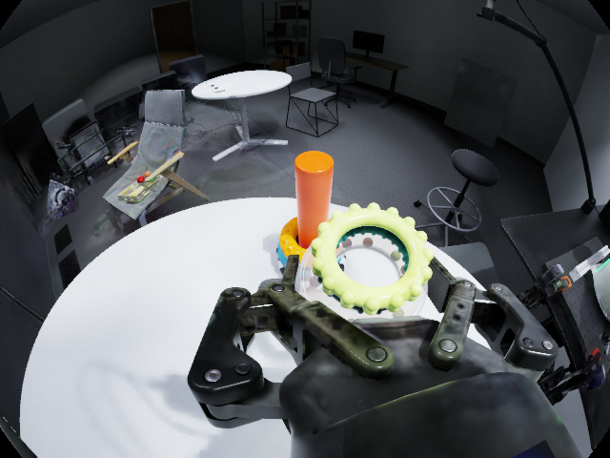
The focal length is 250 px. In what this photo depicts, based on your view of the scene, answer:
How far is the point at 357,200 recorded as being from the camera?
2.09m

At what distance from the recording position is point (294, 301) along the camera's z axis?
4.08 inches

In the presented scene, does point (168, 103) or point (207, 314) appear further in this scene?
point (168, 103)

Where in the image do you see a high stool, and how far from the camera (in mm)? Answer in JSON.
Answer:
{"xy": [484, 176], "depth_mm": 1216}

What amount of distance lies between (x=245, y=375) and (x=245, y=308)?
0.04 m

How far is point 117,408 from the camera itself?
0.709ft

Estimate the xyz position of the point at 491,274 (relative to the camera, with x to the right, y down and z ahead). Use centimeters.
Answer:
(99.9, 24.3, 107.2)

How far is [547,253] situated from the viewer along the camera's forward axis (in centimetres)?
39.2

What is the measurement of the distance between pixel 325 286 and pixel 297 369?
0.05m

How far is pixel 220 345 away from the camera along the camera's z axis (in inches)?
3.00

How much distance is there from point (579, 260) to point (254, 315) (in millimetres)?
761

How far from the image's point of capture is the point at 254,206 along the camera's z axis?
483 mm

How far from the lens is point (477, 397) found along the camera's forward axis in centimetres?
3.0

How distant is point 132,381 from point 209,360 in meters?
0.33

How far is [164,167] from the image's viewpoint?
1421 millimetres

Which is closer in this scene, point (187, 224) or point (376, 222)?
point (376, 222)

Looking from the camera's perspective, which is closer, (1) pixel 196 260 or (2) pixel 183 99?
(1) pixel 196 260

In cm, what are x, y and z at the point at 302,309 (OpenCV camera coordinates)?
(-0.1, 3.0, 9.1)
